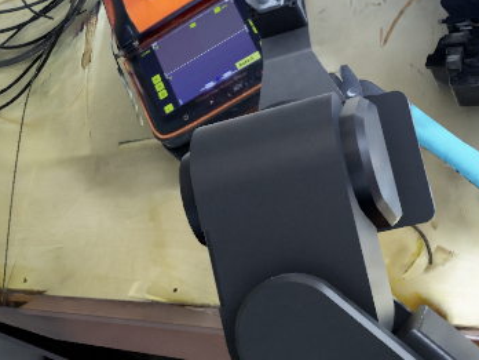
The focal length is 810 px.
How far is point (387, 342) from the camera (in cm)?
27.2
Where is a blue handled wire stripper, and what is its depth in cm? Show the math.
Position in the image: (467, 167)
Endpoints: (450, 166), (466, 144)
Apparent size = √((466 - 450)² + (166 - 144)²) = 27 px
Physical size ≈ 1.6 cm
Distance from the camera = focal length × physical size / apparent size = 810 × 1.6 / 27 = 48.0 cm
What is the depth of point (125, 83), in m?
0.680
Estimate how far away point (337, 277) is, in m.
0.289
